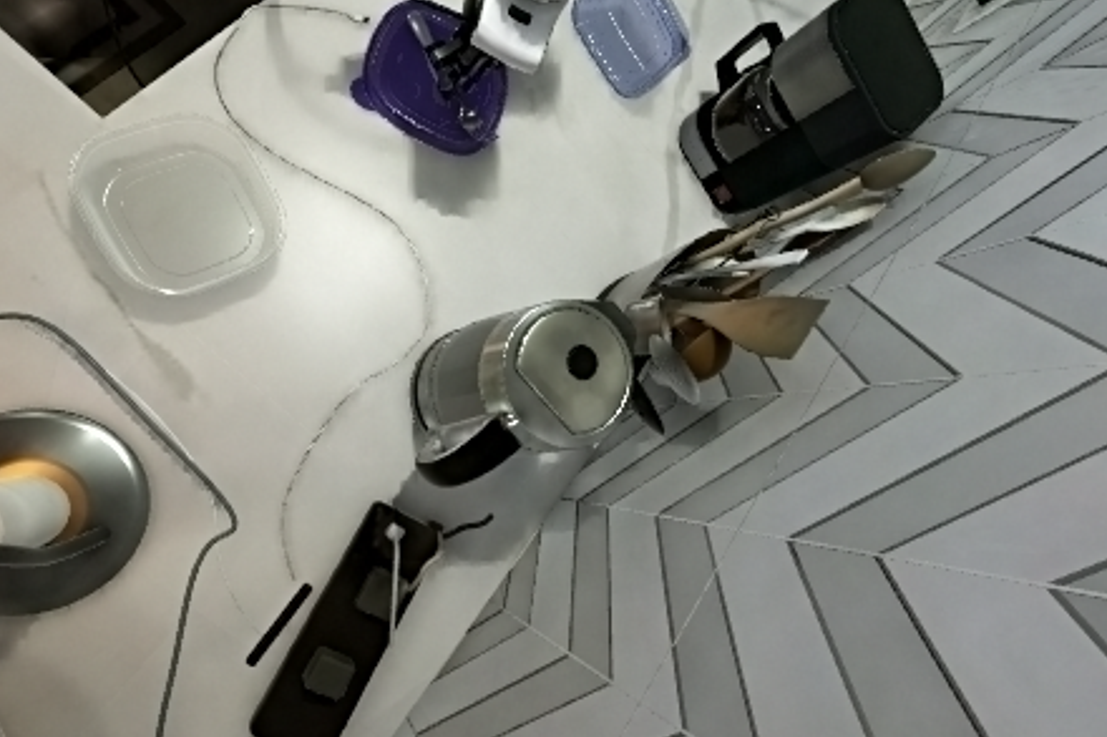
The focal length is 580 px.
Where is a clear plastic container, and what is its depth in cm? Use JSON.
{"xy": [220, 212], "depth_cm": 60.2}
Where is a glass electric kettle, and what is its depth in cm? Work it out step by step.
Pixel: (542, 363)
Opposite edges: (500, 314), (541, 452)
Apparent size = sqrt((541 - 500)**2 + (452 - 314)**2) = 144 px
Actual size ~ 12.4 cm
Depth = focal length * actual size / apparent size = 580 * 12.4 / 144 = 49.9 cm
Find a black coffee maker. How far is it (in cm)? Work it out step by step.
Pixel: (881, 81)
Opposite edges: (772, 57), (857, 159)
Apparent size = sqrt((857 - 772)**2 + (159 - 57)**2) = 133 px
Actual size ~ 15.6 cm
Depth = focal length * actual size / apparent size = 580 * 15.6 / 133 = 68.0 cm
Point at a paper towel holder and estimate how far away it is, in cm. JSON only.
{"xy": [56, 491], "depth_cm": 49.9}
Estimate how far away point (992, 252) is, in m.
0.465
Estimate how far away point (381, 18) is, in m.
0.690
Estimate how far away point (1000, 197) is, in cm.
50.5
